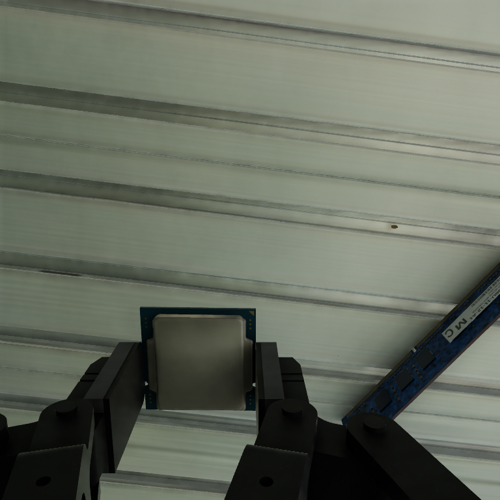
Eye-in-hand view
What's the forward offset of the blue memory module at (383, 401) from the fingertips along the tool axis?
7.2 cm.

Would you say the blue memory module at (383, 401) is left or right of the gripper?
Right.

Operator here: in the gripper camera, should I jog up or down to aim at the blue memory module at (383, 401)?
Down.

